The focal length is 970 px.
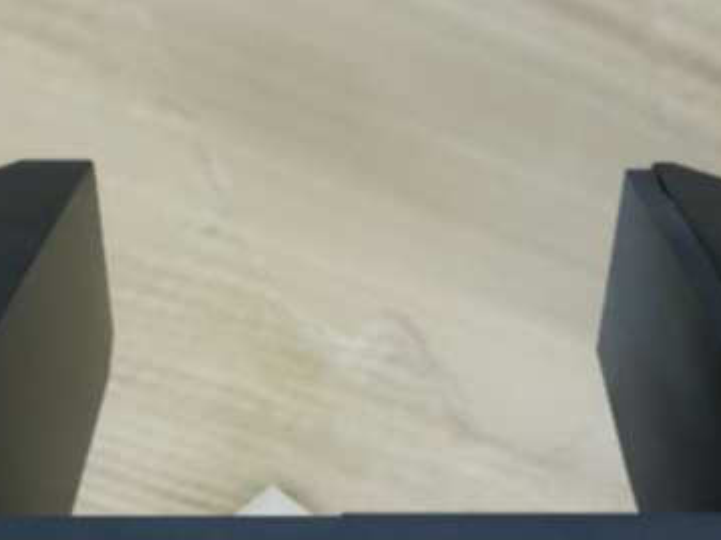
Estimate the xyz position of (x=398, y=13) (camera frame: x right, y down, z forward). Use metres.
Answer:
(0.006, -0.041, 0.151)

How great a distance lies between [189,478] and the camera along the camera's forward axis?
7.80 inches

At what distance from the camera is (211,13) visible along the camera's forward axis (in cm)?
15.1

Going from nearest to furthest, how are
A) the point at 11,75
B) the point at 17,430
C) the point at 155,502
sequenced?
the point at 17,430 → the point at 11,75 → the point at 155,502

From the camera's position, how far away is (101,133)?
6.34 inches

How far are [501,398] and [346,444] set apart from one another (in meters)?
0.032

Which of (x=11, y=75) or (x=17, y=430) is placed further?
(x=11, y=75)

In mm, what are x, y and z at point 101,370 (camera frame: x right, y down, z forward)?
(-25, 10, 95)

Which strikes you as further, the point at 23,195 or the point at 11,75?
the point at 11,75

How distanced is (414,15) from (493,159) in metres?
0.029

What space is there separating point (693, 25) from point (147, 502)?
139 mm

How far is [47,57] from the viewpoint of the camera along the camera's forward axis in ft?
0.506

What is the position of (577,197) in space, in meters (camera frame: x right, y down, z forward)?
(0.038, -0.013, 0.168)

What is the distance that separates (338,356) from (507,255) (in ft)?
0.122

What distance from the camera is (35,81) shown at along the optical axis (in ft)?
0.513

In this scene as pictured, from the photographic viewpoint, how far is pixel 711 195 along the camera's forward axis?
8.4 centimetres

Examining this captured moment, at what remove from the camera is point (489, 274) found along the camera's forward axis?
0.175 meters

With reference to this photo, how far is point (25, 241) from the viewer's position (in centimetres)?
7.6

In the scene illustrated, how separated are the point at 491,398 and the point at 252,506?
0.053m

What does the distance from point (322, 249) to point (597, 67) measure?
0.057 m

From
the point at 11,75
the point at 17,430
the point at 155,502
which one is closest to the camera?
the point at 17,430

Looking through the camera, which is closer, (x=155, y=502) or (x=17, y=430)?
(x=17, y=430)

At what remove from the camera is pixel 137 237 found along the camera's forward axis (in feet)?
0.560
